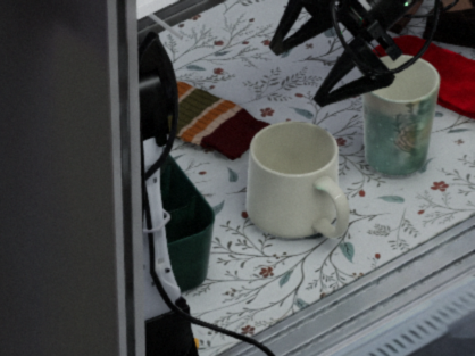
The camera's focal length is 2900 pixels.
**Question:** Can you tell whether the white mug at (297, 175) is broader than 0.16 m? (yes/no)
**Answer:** No.

